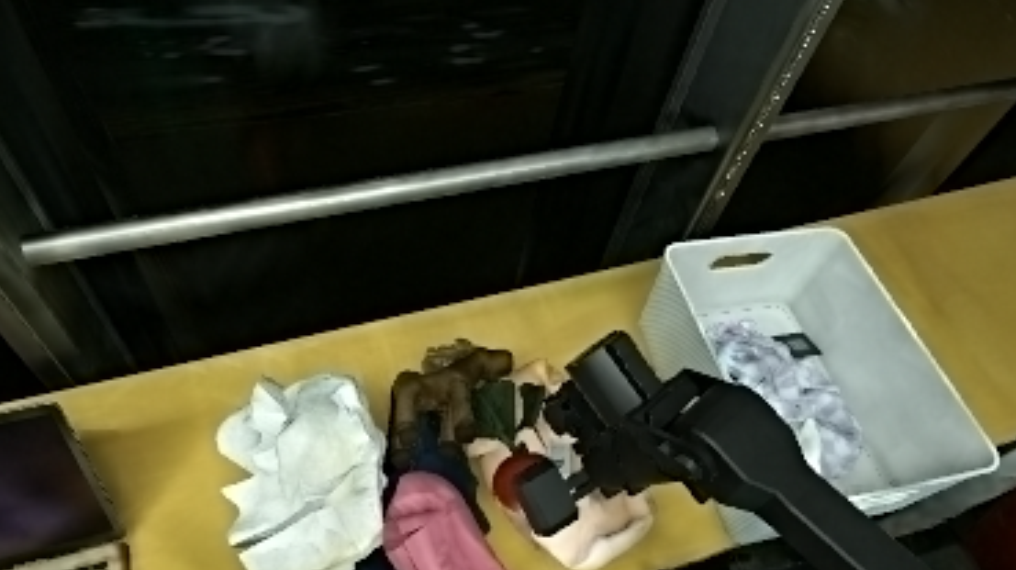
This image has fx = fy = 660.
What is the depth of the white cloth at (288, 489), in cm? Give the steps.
Real size ≈ 18.4 cm
Opposite edges: (223, 494), (385, 484)
Size in pixels = √((385 − 223)² + (494 − 484)²) = 162 px
Distance = focal length × real size ÷ size in pixels = 660 × 18.4 ÷ 162 = 75.0 cm
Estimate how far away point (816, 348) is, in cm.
102.1
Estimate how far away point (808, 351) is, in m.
1.012
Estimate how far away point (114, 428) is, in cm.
83.3
